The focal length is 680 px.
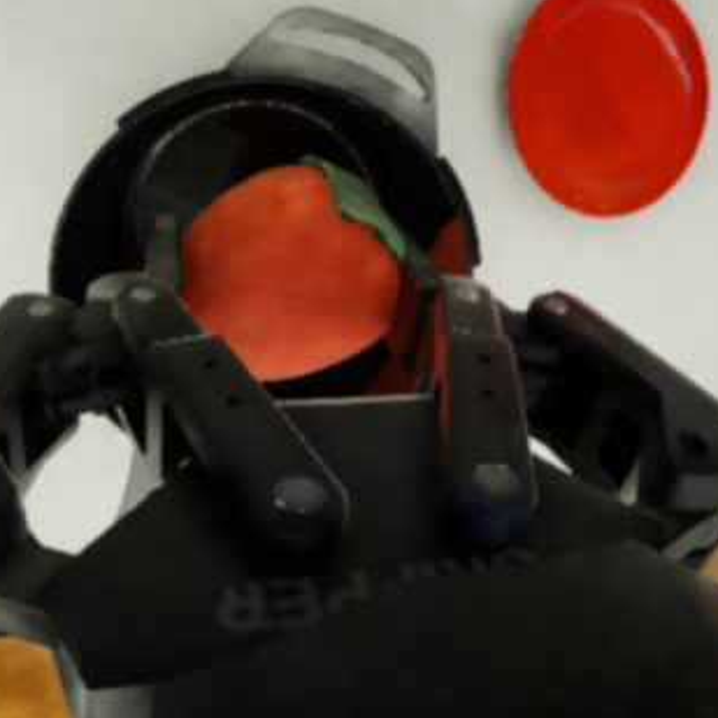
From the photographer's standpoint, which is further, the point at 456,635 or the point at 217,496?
the point at 217,496

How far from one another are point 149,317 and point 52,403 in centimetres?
2.4

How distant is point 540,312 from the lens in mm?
134

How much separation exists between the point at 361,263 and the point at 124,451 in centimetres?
17.9

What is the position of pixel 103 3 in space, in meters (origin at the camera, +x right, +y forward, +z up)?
(-0.085, 0.202, 0.123)

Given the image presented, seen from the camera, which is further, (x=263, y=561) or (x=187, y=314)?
(x=187, y=314)

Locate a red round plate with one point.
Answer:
(593, 40)

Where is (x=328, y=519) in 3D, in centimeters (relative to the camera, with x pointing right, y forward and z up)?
(-0.3, 7.7, -1.8)

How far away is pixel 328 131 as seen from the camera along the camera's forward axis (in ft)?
0.767

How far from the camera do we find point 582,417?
0.458ft

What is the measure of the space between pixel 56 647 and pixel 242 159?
0.628 ft

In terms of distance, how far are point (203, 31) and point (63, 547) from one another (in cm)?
24.1

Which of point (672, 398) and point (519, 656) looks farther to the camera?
point (672, 398)

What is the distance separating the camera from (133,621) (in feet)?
0.222

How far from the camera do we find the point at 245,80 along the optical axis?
0.493ft

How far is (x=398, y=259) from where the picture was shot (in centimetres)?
15.2

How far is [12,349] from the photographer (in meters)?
0.096

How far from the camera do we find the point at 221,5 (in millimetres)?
210
